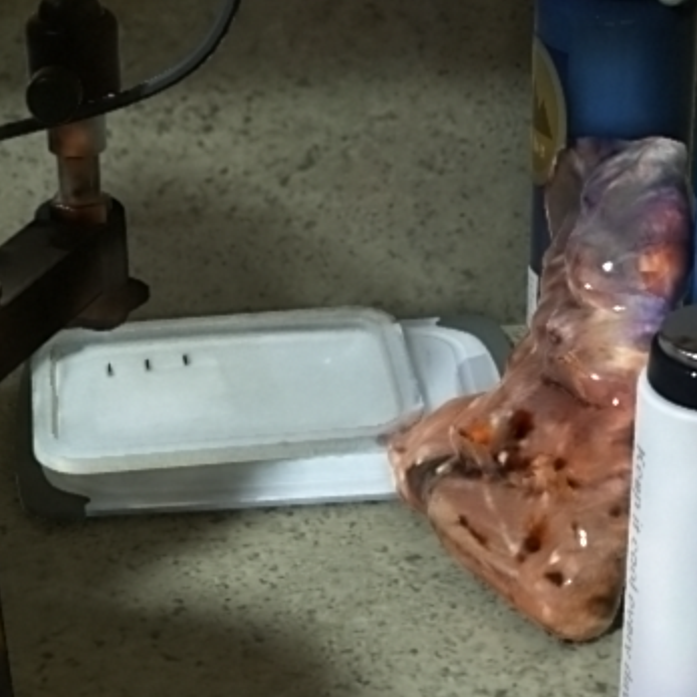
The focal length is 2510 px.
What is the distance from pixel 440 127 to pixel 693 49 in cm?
17.4

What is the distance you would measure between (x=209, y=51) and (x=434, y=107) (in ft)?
3.00

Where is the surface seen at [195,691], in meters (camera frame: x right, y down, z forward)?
(-0.078, 0.175, 1.270)

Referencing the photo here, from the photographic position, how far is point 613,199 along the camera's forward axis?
1402 millimetres

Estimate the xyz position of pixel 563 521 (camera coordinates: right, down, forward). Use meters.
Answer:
(0.112, 0.090, 1.310)

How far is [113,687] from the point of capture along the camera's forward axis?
127.4cm

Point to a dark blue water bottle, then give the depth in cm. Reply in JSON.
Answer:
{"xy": [625, 25], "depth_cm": 141.3}

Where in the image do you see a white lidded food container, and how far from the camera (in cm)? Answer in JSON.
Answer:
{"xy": [326, 366], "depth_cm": 154.5}

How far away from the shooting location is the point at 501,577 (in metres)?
1.32

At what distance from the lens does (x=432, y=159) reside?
5.095 ft

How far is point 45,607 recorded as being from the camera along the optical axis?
1338mm

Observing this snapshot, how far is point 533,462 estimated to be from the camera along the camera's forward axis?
1343 mm

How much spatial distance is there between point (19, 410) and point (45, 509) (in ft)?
0.38

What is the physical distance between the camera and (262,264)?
157.7cm

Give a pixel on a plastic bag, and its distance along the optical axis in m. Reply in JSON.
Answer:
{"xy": [525, 513], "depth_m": 1.330}

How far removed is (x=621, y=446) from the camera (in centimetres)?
132.8
